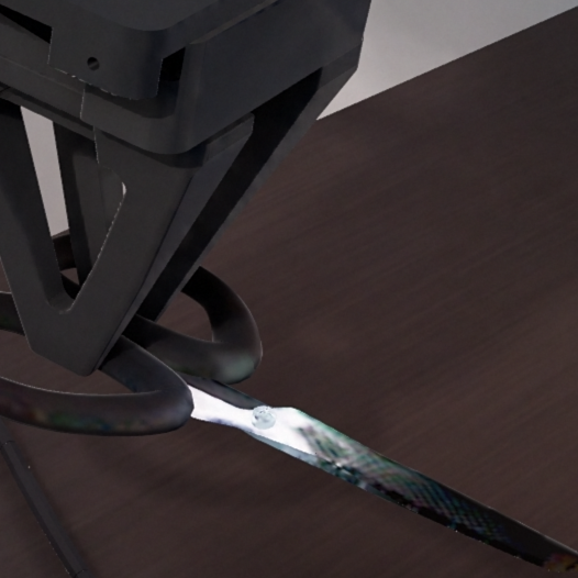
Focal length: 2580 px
farther from lens, point (252, 566) or point (278, 80):
point (252, 566)
nearer of point (106, 248) and point (278, 478):
point (106, 248)
camera depth of the scissors at pixel (159, 357):
516 mm
true distance the scissors at pixel (159, 357) to point (546, 507):
126 mm
sensor-to-point (413, 312) distance:
662 mm
estimated depth of point (219, 110):
453 mm
point (546, 507) range from camera:
600 mm
Distance (point (413, 312), point (219, 110)):
217 mm
